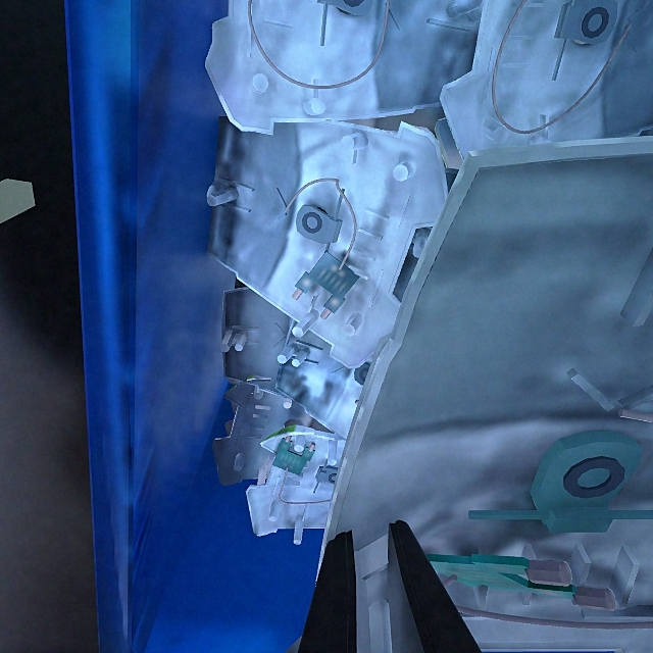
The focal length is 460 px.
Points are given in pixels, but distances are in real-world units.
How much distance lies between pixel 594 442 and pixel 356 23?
6.92 inches

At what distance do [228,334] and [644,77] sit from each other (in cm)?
24.1

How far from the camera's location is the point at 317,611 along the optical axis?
2.19 inches

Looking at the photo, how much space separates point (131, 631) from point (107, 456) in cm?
12.6

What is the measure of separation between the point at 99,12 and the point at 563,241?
0.113m

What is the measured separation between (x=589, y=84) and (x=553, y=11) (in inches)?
1.26

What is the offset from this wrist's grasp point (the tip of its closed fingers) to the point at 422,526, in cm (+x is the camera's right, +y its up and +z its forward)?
(1.0, 0.1, 0.7)

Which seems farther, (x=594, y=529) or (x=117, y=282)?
(x=117, y=282)

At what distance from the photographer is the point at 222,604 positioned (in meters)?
0.281

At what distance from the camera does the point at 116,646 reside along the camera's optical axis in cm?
24.1

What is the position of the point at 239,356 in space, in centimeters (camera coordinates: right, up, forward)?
(-5.8, -2.0, 30.4)

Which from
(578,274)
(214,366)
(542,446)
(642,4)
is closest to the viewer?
(578,274)

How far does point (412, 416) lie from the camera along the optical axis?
6.5 cm

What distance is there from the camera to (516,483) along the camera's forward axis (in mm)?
81

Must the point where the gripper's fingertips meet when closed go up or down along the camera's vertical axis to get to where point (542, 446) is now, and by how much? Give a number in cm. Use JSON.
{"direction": "up", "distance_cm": 1.8}

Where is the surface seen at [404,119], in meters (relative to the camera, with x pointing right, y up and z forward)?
(0.037, 0.099, 0.219)

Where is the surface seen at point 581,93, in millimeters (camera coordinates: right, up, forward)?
(103, 94, 184)

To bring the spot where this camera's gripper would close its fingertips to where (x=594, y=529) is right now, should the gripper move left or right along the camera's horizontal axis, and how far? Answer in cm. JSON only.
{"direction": "right", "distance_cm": 3.9}

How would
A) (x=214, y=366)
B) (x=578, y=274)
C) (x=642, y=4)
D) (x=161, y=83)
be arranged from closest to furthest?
(x=578, y=274), (x=161, y=83), (x=642, y=4), (x=214, y=366)

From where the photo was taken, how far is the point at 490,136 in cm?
17.7

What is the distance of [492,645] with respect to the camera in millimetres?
94

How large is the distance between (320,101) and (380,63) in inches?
1.65

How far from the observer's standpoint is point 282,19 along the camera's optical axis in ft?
0.565

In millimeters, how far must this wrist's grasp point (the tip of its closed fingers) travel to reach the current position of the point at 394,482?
14

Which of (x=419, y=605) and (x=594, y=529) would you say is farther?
(x=594, y=529)

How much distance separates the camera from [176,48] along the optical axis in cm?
13.2

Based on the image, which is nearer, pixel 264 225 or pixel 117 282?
pixel 117 282
